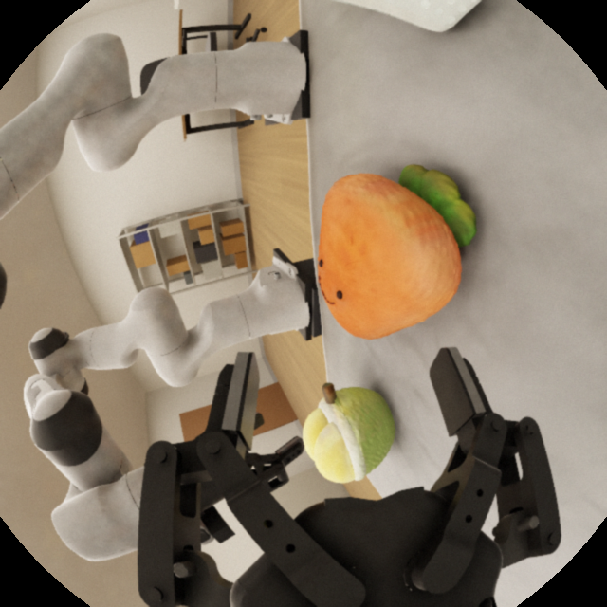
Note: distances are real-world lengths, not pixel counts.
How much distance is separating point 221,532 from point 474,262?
397 mm

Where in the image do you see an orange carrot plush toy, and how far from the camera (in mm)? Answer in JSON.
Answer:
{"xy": [413, 250], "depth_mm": 168}

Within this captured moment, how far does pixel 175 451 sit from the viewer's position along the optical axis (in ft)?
0.22

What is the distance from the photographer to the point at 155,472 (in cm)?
5.9

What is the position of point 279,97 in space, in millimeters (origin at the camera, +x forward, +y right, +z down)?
(322, -40, -338)

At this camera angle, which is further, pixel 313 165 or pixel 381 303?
pixel 313 165

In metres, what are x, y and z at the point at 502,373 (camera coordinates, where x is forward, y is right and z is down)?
(0.180, 0.184, 0.064)

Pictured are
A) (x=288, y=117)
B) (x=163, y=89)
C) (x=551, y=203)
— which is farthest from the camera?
(x=288, y=117)

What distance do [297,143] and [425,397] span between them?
172.4 cm

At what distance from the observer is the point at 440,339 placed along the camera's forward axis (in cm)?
25.0

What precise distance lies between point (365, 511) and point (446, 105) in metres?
0.27

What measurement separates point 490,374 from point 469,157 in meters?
0.20

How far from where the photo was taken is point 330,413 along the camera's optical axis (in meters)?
0.37

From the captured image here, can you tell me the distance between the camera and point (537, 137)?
0.312ft

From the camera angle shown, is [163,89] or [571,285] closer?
[571,285]

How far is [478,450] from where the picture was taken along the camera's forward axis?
2.49 inches

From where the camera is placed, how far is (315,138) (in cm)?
35.7

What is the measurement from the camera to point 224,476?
6.2cm
